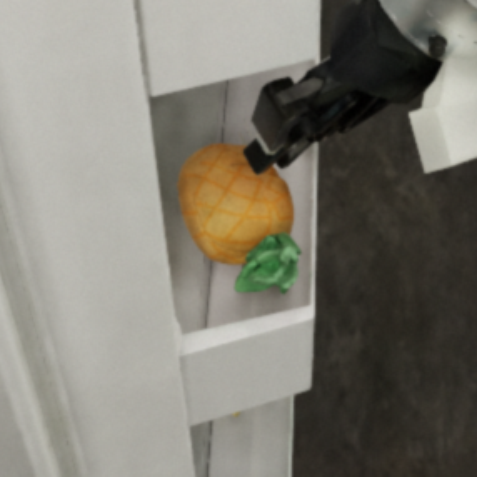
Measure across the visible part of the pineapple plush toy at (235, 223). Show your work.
Actual size ≈ 7.7 cm
Endpoints: (195, 244), (291, 196)
Size in pixels = √((291 − 195)² + (244 − 196)²) = 107 px
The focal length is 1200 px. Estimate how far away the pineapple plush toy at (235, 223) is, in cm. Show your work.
Depth = focal length × actual size ÷ size in pixels = 1200 × 7.7 ÷ 107 = 86.4 cm
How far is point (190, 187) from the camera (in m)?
0.863
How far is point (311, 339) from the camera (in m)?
0.799
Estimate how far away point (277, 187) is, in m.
0.872
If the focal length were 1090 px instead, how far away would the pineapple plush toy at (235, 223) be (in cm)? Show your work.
Depth = focal length × actual size ÷ size in pixels = 1090 × 7.7 ÷ 107 = 78.4 cm
